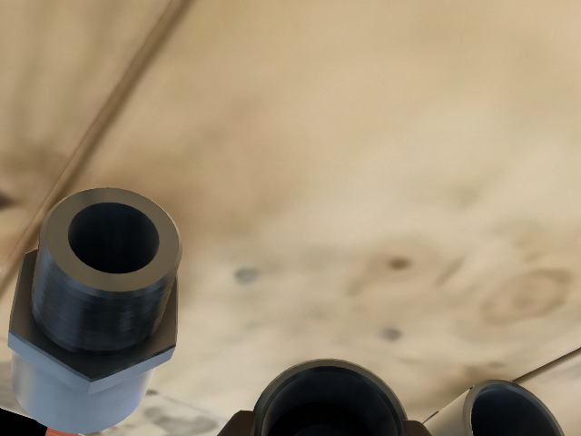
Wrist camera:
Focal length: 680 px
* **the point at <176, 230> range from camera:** 104 mm
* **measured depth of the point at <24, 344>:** 103 mm
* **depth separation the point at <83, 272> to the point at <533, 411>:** 50 mm
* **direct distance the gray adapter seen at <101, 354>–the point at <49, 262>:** 19 mm
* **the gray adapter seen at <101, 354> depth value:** 105 mm
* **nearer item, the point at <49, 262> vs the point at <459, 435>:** the point at <49, 262>
